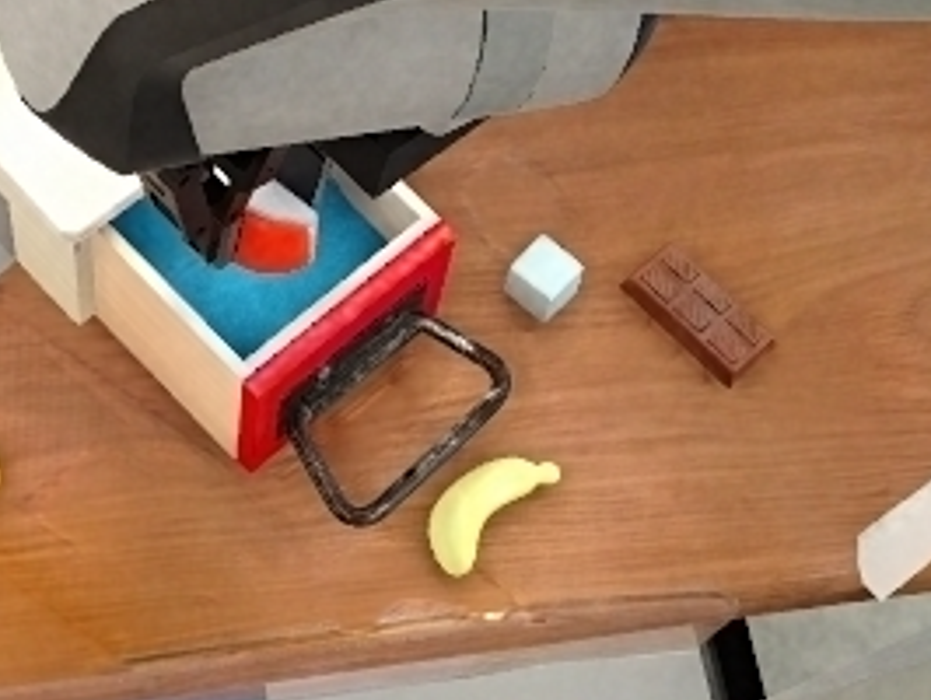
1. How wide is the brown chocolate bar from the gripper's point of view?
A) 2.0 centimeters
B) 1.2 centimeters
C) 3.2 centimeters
C)
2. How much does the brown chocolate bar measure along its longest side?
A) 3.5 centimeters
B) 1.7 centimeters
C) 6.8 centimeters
C)
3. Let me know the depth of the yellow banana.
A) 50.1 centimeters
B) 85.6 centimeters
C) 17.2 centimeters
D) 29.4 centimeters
B)
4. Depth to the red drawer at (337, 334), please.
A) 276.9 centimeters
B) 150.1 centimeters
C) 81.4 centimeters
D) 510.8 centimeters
C)
